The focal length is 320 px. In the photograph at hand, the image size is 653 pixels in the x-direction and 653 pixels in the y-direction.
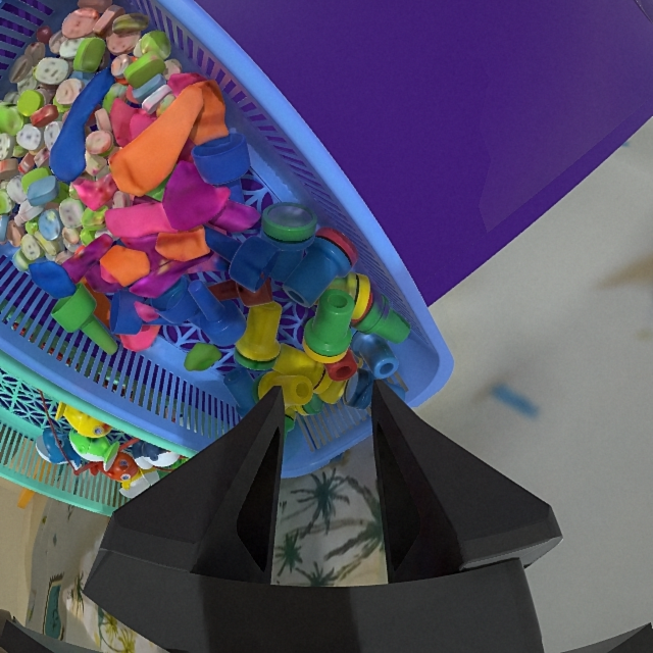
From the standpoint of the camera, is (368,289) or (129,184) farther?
(368,289)

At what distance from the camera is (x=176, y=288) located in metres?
0.136

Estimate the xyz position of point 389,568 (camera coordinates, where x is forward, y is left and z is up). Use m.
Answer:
(0.076, -0.019, -0.073)

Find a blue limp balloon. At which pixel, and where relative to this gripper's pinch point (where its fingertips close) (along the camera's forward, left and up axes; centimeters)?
(65,157), offset (-3.9, 9.1, 8.4)

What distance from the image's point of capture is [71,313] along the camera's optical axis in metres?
0.102

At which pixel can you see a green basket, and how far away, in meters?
(15,370), 0.087 meters

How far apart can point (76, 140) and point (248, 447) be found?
11.6 centimetres

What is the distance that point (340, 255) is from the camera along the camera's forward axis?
128 millimetres

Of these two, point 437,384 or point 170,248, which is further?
point 437,384

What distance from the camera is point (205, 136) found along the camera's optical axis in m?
0.095

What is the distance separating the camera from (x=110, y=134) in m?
0.081

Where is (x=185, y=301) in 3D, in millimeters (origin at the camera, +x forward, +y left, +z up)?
(122, 58, 10)

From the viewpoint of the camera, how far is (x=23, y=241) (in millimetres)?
90

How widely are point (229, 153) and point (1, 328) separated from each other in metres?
0.110

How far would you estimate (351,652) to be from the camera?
0.087 feet

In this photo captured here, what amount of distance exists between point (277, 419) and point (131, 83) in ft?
0.411

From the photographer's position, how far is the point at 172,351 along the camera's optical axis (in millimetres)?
158

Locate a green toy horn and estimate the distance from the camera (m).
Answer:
[333,342], 0.144 m

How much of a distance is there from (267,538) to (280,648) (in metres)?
0.059

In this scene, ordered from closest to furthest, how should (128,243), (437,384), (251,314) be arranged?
(128,243) → (251,314) → (437,384)
